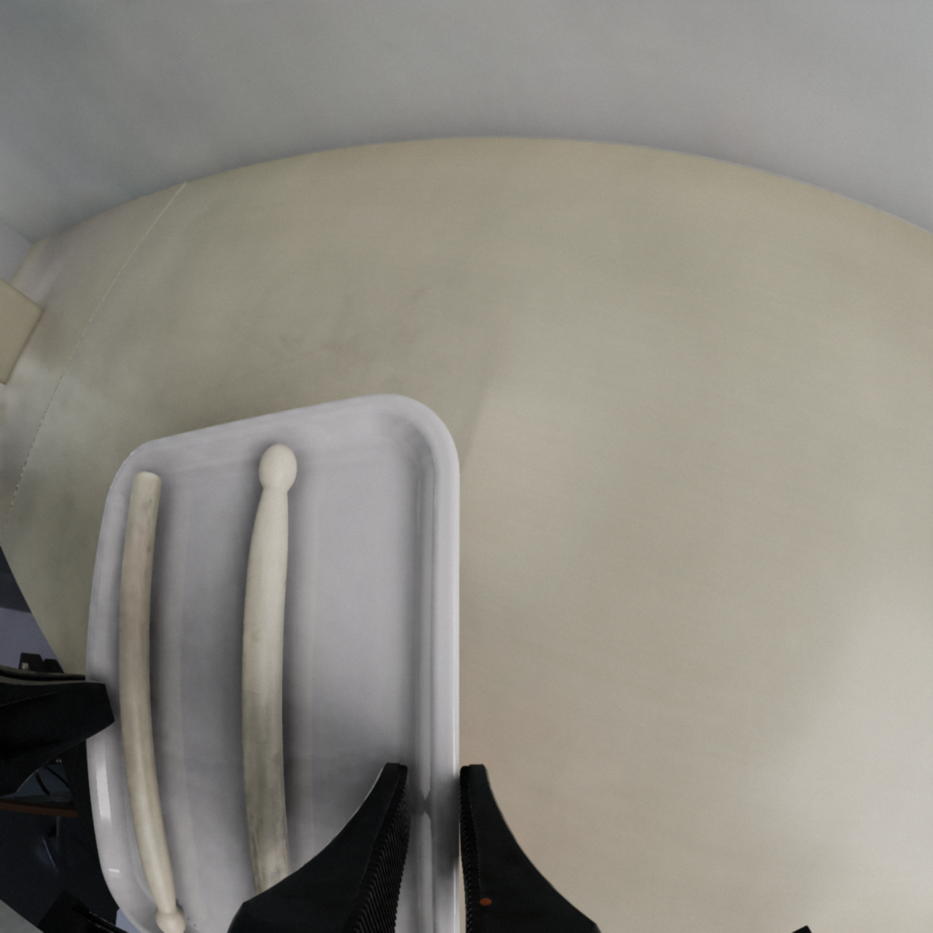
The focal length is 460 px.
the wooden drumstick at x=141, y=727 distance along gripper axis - 0.023 m.
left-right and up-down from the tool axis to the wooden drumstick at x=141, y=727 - Left 0.127 m / down 0.017 m.
